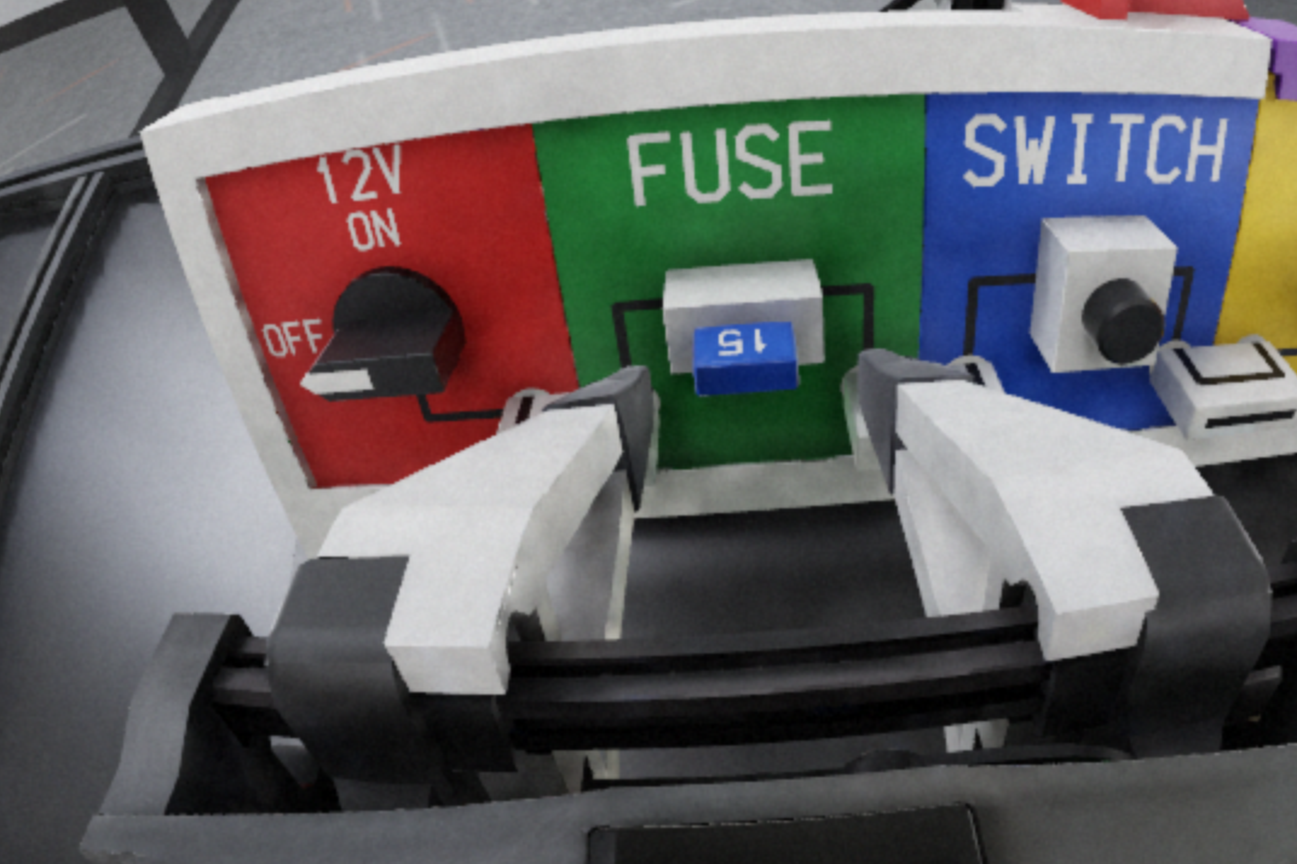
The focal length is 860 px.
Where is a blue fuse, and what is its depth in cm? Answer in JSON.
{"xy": [753, 354], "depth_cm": 16.3}
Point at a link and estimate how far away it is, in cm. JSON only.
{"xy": [1201, 400], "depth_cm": 18.3}
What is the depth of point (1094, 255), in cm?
16.8
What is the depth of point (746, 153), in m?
0.171
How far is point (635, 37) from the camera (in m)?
0.157
